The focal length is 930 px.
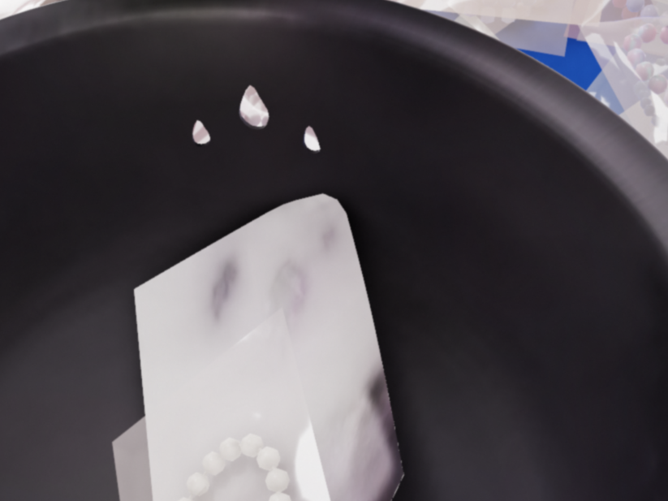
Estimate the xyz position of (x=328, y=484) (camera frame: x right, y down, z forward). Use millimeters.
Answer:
(-2, 77, 306)

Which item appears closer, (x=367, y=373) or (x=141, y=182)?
(x=367, y=373)

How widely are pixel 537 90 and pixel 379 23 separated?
62 millimetres

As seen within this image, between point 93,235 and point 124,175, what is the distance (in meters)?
0.031

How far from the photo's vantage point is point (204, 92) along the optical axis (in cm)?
35.8

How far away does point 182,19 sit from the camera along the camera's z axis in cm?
33.8

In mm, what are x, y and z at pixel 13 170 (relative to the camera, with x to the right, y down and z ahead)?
(-125, -31, 360)

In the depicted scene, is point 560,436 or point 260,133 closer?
point 560,436

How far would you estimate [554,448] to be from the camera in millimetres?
330

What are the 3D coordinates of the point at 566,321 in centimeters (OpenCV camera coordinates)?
(8.0, 2.4, 32.1)

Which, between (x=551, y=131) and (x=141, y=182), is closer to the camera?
(x=551, y=131)

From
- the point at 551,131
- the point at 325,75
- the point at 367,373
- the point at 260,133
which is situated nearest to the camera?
the point at 551,131

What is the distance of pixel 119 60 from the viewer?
0.347 m

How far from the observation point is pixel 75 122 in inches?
14.13

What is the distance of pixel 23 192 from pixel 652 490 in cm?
25.4

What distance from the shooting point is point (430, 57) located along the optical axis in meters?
0.318

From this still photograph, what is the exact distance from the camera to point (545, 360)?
13.21 inches

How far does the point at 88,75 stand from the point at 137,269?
0.088 meters

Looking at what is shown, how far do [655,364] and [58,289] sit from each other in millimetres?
239

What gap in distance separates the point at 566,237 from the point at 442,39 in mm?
80

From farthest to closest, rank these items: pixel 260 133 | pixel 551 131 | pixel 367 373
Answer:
pixel 260 133
pixel 367 373
pixel 551 131

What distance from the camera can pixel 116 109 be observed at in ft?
1.180

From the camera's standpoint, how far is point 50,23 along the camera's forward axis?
34.1cm
